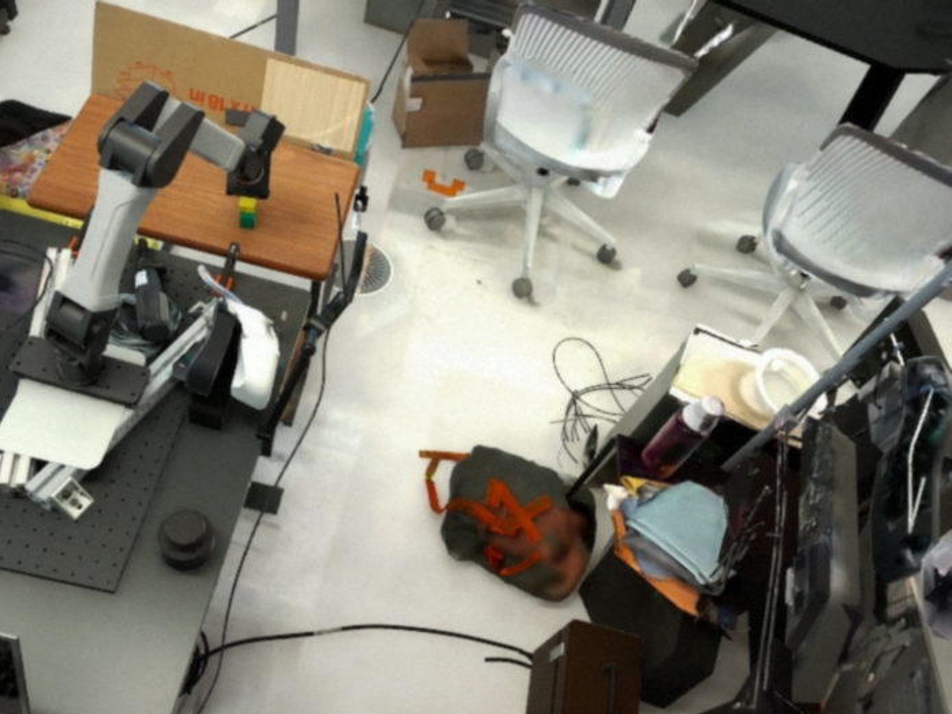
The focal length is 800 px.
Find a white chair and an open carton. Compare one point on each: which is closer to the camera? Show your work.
White chair: at (883, 221), depth ≈ 223.8 cm
Open carton: at (441, 82), depth ≈ 275.1 cm
Compare the depths: 223.8 < 275.1
Closer: white chair
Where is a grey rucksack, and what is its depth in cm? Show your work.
Pixel: (545, 539)
Opposite edges: (427, 490), (592, 550)
Size in pixels = √((592 - 427)² + (550 - 490)²) = 176 px
Real size ≈ 47.1 cm
Depth = focal length · real size / size in pixels = 800 · 47.1 / 176 = 214.1 cm
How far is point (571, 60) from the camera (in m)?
2.14
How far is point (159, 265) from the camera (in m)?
1.43
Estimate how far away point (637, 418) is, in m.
2.10
